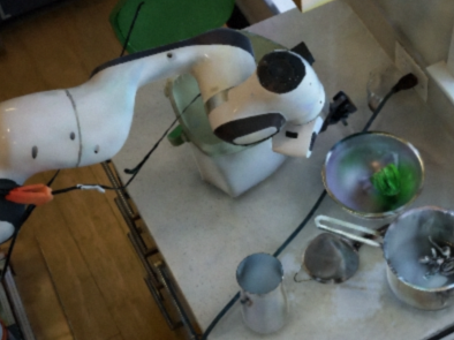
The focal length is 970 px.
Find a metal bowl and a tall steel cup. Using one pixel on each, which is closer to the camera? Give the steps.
Metal bowl: pixel (343, 179), depth ≈ 192.8 cm
Tall steel cup: pixel (273, 314), depth ≈ 170.1 cm
Depths: 170.1 < 192.8
Answer: tall steel cup
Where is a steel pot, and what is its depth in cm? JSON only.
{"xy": [437, 219], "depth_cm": 181.3}
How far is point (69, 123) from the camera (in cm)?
130.2
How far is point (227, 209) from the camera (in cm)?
190.5
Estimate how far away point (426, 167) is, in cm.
196.4
